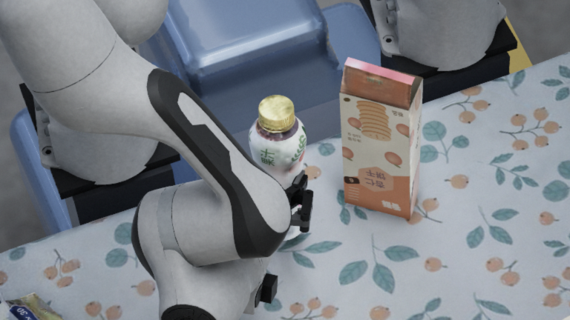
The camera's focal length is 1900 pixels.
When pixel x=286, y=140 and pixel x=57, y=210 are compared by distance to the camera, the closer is pixel x=286, y=140.
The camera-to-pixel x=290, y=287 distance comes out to 8.0 feet.
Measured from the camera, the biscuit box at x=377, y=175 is 8.0 feet away.
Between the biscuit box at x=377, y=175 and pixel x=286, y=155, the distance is 0.5 feet.
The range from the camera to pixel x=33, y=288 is 8.1 feet.
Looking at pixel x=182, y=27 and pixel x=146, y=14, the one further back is pixel x=182, y=27.
